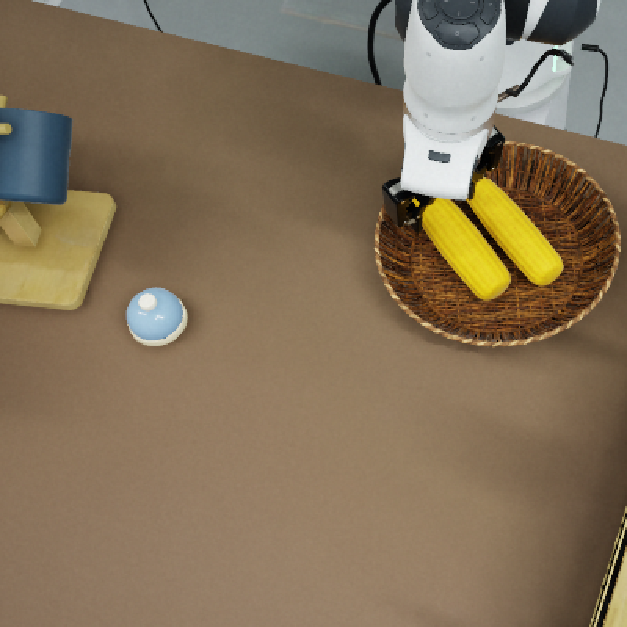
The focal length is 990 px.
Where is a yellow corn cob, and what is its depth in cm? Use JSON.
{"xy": [482, 268], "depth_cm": 109.3}
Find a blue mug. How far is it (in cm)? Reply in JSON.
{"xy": [33, 155], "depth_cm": 103.4}
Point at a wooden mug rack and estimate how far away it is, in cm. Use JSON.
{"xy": [13, 267], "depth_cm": 117.2}
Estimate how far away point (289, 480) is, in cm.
104.2
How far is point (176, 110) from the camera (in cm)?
129.9
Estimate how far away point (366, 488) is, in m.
1.034
